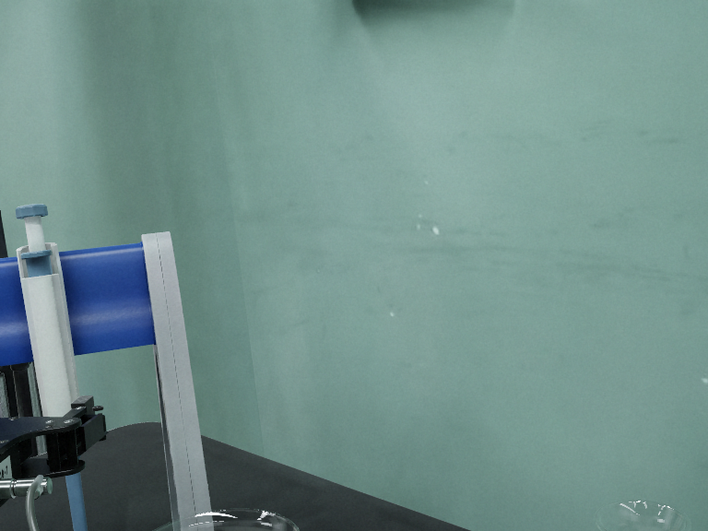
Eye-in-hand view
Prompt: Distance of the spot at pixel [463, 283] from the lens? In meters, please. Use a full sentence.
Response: In camera coordinates, the spot at pixel [463, 283] has a depth of 0.987 m.

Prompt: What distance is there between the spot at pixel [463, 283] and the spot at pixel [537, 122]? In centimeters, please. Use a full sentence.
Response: The actual distance between the spot at pixel [463, 283] and the spot at pixel [537, 122] is close to 21.1 cm.

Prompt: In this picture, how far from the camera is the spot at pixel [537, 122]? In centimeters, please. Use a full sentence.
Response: The camera is separated from the spot at pixel [537, 122] by 87.6 cm.

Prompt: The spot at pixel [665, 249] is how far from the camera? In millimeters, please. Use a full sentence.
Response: Measured from the camera, the spot at pixel [665, 249] is 810 mm away.

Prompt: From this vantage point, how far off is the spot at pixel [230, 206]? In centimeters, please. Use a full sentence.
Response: Seen from the camera, the spot at pixel [230, 206] lies at a depth of 126.2 cm.

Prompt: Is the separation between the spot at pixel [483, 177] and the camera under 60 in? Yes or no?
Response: Yes

